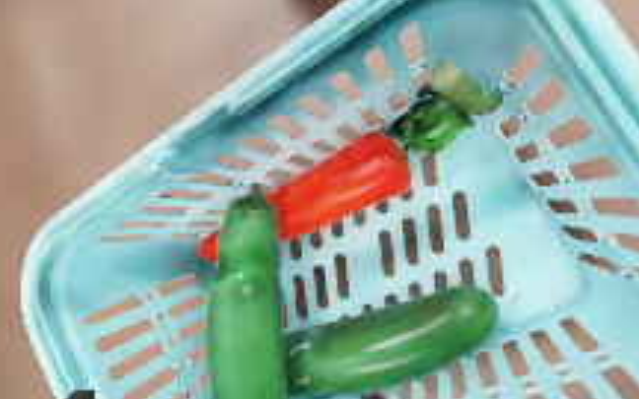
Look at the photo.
Between the carrot at (377, 169) and pixel (628, 237), what's the distance in cm? Format: JSON Answer: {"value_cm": 15.2}
What distance is pixel (460, 69) from the camera at in cm? Format: JSON Answer: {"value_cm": 25.2}
In this image, which is closer: pixel (362, 78) or the green cucumber at (249, 273)? Format: JSON Answer: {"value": "pixel (362, 78)"}
